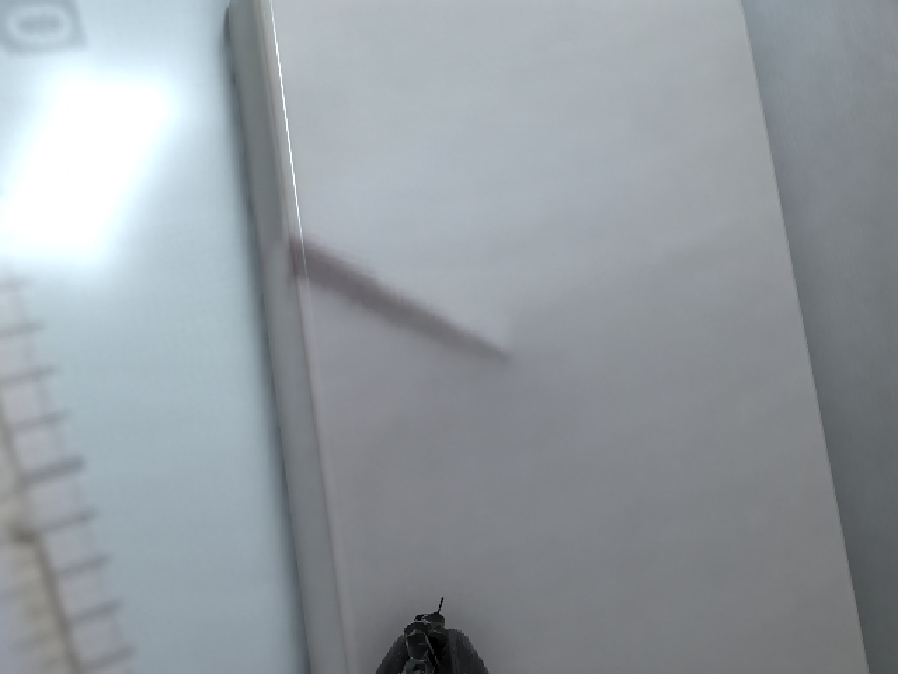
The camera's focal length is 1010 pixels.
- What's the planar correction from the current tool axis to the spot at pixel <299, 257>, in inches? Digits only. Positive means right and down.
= (-0.5, -1.4)
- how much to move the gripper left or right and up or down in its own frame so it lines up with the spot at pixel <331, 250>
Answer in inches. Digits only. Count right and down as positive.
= (-0.4, -1.4)
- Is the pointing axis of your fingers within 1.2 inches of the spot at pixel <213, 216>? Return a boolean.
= false
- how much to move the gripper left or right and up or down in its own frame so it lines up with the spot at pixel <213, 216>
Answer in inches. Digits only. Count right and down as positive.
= (-1.0, -1.4)
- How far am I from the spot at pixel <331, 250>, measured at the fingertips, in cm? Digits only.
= 4.4
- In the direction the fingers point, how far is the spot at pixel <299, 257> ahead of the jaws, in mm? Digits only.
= 24
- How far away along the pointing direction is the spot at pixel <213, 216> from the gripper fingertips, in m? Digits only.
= 0.037
